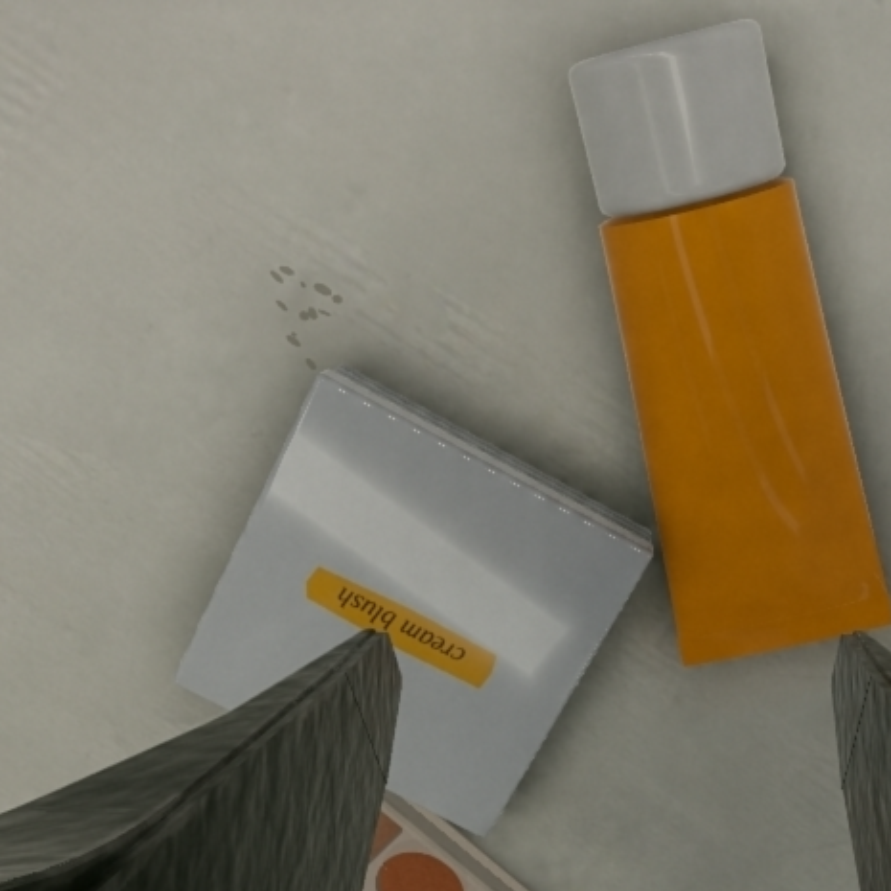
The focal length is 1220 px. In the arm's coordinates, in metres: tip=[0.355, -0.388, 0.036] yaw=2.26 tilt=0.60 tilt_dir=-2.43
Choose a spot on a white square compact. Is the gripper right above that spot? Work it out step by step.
White square compact: pixel (481, 694)
Spot straight below the gripper: (634, 432)
Offset right in the image ≈ -0.029 m
Offset up in the image ≈ -0.050 m
Image right, in the arm's axes = (cos(yaw), sin(yaw)) = (cos(2.26), sin(2.26)) = (-0.636, 0.772)
Image up, in the arm's axes = (-sin(yaw), cos(yaw)) = (-0.772, -0.636)
Move = offset right × image right + offset up × image up = -0.029 × (-0.636, 0.772) + (-0.050) × (-0.772, -0.636) = (0.057, 0.009) m
New position = tip + move = (0.355, -0.388) + (0.057, 0.009) = (0.412, -0.379) m
Distance to move = √(0.057² + 0.009²) = 0.058 m
Lined up (within 0.02 m)? 0.058 ≥ 0.02, so no
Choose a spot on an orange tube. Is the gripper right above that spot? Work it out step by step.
Orange tube: pixel (729, 349)
Spot straight below the gripper: (634, 432)
Offset right in the image ≈ 0.018 m
Offset up in the image ≈ 0.020 m
Image right, in the arm's axes = (cos(yaw), sin(yaw)) = (cos(2.26), sin(2.26)) = (-0.636, 0.772)
Image up, in the arm's axes = (-sin(yaw), cos(yaw)) = (-0.772, -0.636)
Move = offset right × image right + offset up × image up = 0.018 × (-0.636, 0.772) + 0.020 × (-0.772, -0.636) = (-0.027, 0.001) m
New position = tip + move = (0.355, -0.388) + (-0.027, 0.001) = (0.328, -0.387) m
Distance to move = √((-0.027)² + 0.001²) = 0.027 m
Lined up (within 0.02 m)? 0.027 ≥ 0.02, so no
